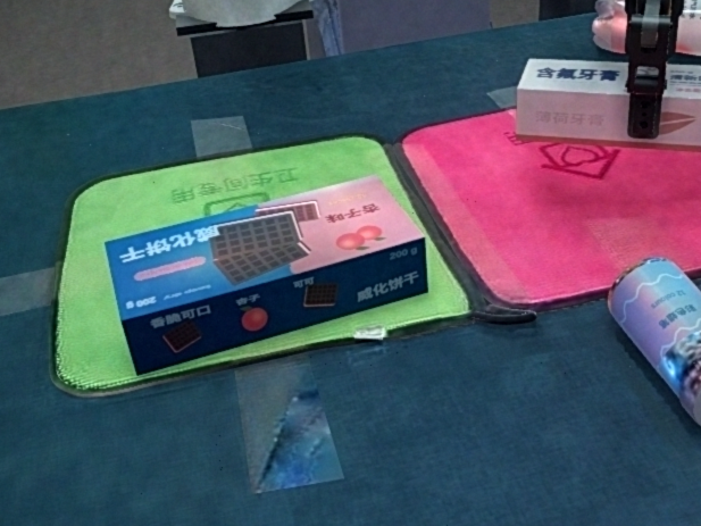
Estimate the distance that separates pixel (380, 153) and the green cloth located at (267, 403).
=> 0.323 m
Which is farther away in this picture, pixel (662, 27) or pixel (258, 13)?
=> pixel (258, 13)
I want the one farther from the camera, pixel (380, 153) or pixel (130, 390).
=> pixel (380, 153)
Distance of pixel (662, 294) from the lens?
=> 0.563 m
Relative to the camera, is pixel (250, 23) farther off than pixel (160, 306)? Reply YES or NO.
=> YES
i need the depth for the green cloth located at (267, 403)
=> 0.591 m
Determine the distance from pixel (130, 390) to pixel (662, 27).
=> 0.416 m
